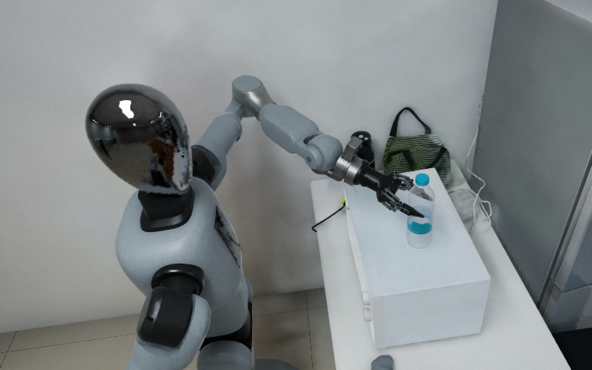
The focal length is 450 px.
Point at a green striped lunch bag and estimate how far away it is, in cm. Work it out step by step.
Pixel: (404, 152)
Edge pixels: (387, 139), (449, 152)
Span in the image = sqrt((449 - 387)**2 + (152 - 139)**2) = 63 px
True span ~ 23.3 cm
Distance = focal length * true span / span in the image = 450 * 23.3 / 63 = 166.4 cm
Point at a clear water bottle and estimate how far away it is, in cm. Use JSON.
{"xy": [423, 197], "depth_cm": 108.2}
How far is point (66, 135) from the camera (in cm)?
172.1
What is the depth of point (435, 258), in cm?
120.0
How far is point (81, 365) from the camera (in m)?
2.259
